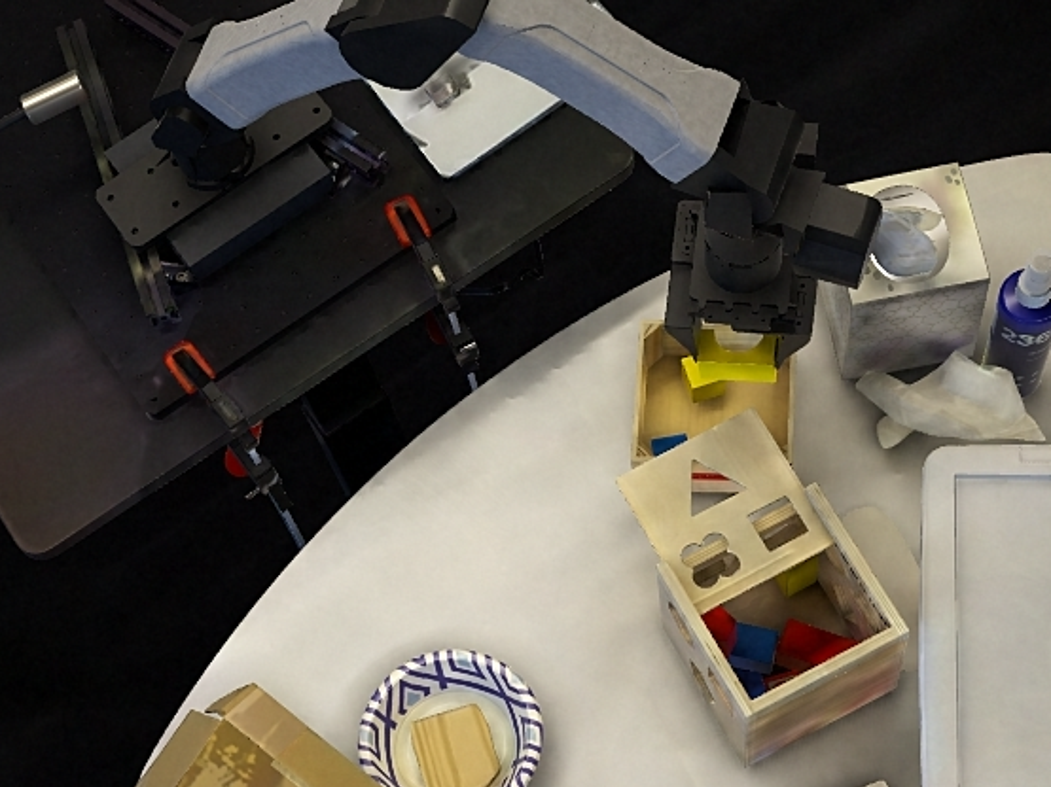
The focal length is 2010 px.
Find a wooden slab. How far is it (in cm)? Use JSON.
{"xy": [449, 746], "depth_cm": 164.6}
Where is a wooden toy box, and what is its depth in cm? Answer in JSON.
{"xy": [743, 559], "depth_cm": 154.2}
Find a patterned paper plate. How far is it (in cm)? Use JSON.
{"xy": [449, 678], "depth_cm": 166.0}
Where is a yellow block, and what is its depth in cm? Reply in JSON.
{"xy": [762, 360], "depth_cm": 157.2}
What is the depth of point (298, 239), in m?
1.663
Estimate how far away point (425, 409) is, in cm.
260.6
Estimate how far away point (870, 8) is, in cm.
272.3
